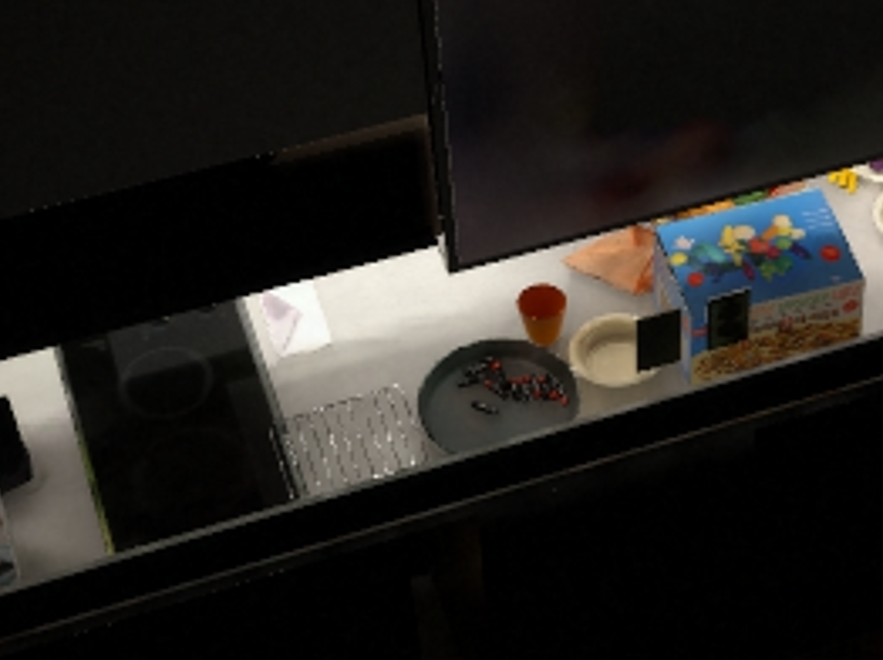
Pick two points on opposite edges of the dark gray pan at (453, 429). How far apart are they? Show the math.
Actual size ≈ 24.3 cm
Edges: (418, 412), (568, 368)
Size in pixels = √((568 - 418)² + (412 - 368)²) = 156 px
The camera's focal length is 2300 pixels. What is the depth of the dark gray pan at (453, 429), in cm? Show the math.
Depth = focal length · actual size / size in pixels = 2300 · 24.3 / 156 = 358.3 cm
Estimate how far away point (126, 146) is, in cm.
273.6
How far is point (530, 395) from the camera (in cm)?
357.7
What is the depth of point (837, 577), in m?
4.030
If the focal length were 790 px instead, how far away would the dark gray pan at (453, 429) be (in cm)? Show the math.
Depth = focal length · actual size / size in pixels = 790 · 24.3 / 156 = 123.1 cm
